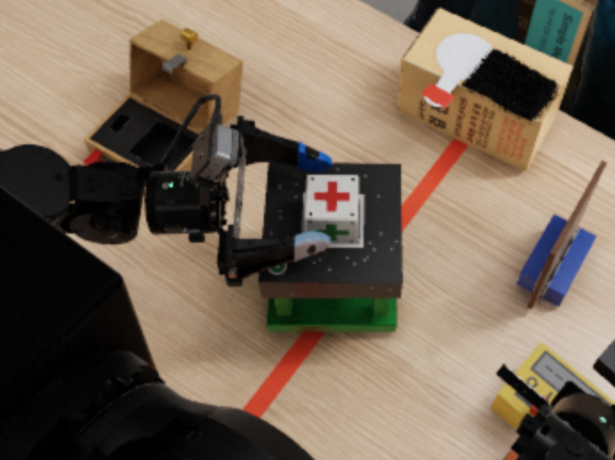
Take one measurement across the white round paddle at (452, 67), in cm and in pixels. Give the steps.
True size ≈ 4.1 cm
Endpoints: (437, 56), (465, 78)
Apparent size = √((465 − 437)² + (78 − 56)²) = 36 px
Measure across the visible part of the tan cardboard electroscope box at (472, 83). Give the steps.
True size ≈ 18.6 cm
Endpoints: (406, 53), (553, 121)
Apparent size = √((553 − 406)² + (121 − 53)²) = 162 px
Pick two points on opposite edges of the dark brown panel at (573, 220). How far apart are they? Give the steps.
True size ≈ 16.8 cm
Endpoints: (527, 305), (606, 162)
Apparent size = √((606 − 527)² + (305 − 162)²) = 163 px
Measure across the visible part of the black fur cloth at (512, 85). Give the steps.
True size ≈ 8.8 cm
Endpoints: (477, 66), (547, 105)
Apparent size = √((547 − 477)² + (105 − 66)²) = 80 px
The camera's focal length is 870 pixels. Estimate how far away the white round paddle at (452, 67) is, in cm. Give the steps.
Distance from the camera = focal length × true size ÷ apparent size = 870 × 4.1 ÷ 36 = 99.1 cm
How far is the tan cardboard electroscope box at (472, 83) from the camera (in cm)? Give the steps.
Distance from the camera = focal length × true size ÷ apparent size = 870 × 18.6 ÷ 162 = 99.9 cm
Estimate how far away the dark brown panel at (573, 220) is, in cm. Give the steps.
Distance from the camera = focal length × true size ÷ apparent size = 870 × 16.8 ÷ 163 = 89.7 cm
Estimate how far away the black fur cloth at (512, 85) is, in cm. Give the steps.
Distance from the camera = focal length × true size ÷ apparent size = 870 × 8.8 ÷ 80 = 95.7 cm
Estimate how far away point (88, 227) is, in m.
0.76
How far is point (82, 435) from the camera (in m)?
0.33
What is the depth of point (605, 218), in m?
0.99
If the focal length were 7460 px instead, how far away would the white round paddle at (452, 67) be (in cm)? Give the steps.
Distance from the camera = focal length × true size ÷ apparent size = 7460 × 4.1 ÷ 36 = 849.6 cm
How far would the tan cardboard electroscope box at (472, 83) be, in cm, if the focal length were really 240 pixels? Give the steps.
Distance from the camera = focal length × true size ÷ apparent size = 240 × 18.6 ÷ 162 = 27.6 cm
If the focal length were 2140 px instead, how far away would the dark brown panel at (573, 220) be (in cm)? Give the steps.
Distance from the camera = focal length × true size ÷ apparent size = 2140 × 16.8 ÷ 163 = 220.6 cm
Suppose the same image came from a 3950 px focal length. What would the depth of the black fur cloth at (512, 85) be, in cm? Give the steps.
Distance from the camera = focal length × true size ÷ apparent size = 3950 × 8.8 ÷ 80 = 434.5 cm
